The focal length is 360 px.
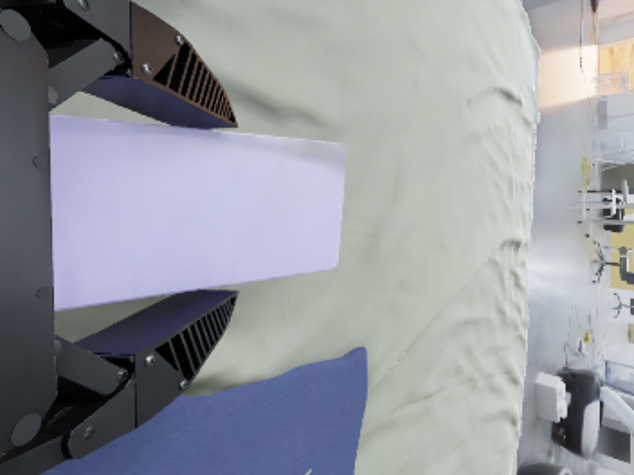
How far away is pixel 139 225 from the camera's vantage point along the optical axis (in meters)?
0.15

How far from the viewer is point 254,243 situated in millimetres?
189

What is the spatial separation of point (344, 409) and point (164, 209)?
272 millimetres

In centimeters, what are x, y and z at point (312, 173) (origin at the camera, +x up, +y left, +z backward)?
(4.1, 0.0, -21.2)

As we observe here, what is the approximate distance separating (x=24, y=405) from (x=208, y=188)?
0.349ft

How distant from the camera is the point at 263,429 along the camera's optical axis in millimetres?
293

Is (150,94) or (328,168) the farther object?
(328,168)

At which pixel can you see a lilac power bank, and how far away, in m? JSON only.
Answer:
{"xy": [173, 207], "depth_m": 0.160}

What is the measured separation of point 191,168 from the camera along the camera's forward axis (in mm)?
163

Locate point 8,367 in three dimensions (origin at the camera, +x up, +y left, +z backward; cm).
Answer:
(-2.1, 5.0, -7.4)

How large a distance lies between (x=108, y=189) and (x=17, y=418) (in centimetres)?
8.7

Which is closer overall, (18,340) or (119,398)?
(18,340)

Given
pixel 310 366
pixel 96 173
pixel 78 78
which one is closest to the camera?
pixel 78 78

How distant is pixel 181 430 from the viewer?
248mm

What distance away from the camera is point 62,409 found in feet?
0.36

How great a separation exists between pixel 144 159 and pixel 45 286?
0.277 feet

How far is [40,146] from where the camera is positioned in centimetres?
7.5

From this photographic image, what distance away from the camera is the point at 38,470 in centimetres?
9.9
